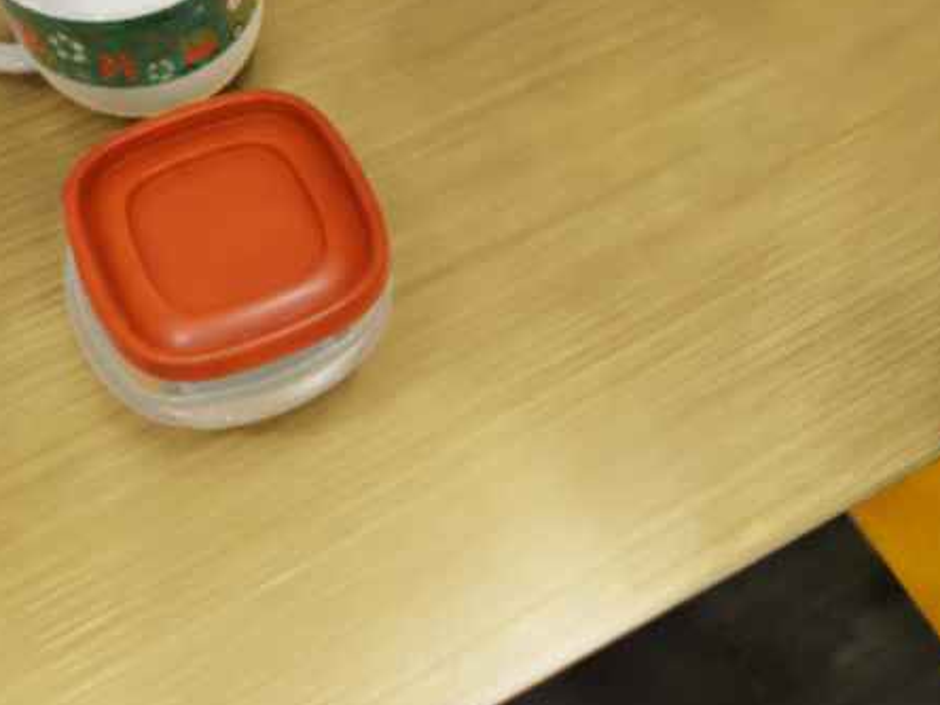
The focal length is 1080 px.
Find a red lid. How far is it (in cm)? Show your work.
Pixel: (208, 212)
Endpoints: (85, 290), (366, 177)
Span in the image = √((366 - 85)² + (290 - 177)²) = 303 px
Real span ≈ 11.2 cm
Distance = focal length × real span / span in the image = 1080 × 11.2 / 303 = 39.9 cm
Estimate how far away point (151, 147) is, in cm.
42.4
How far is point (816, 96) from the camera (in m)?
0.527
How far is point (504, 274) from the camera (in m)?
0.493
